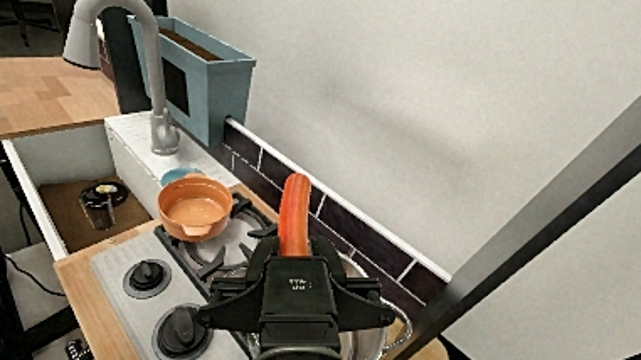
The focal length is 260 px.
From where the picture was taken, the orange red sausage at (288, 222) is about 205mm away.
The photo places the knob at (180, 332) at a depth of 225mm.
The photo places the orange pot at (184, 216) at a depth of 328mm.
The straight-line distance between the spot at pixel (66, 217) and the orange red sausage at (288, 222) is 525mm.
